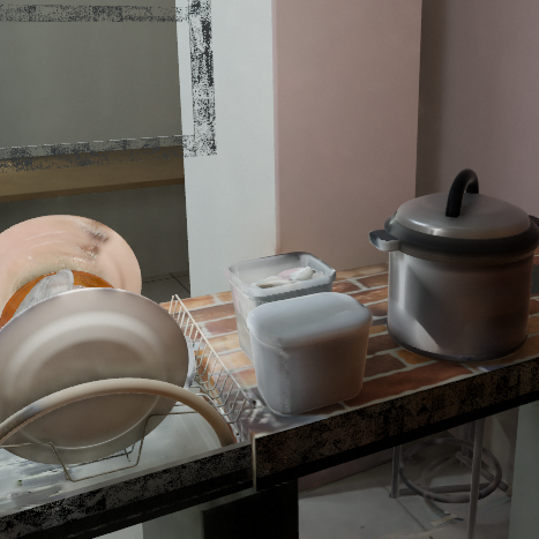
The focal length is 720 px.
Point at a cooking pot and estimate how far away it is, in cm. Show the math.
Pixel: (471, 263)
Opposite edges: (433, 359), (471, 169)
Apparent size = sqrt((471 - 433)^2 + (359 - 169)^2) = 194 px
Real size: about 31.4 cm
Distance from the camera = focal length * real size / apparent size = 720 * 31.4 / 194 = 116.5 cm
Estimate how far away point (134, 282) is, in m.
1.242
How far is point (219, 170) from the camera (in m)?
2.245
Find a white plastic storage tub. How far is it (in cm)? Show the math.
Pixel: (330, 367)
Opposite edges: (255, 372), (364, 370)
Apparent size = sqrt((364 - 255)^2 + (372 - 370)^2) = 109 px
Real size: about 15.7 cm
Distance from the camera = focal length * real size / apparent size = 720 * 15.7 / 109 = 103.7 cm
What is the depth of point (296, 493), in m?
0.997
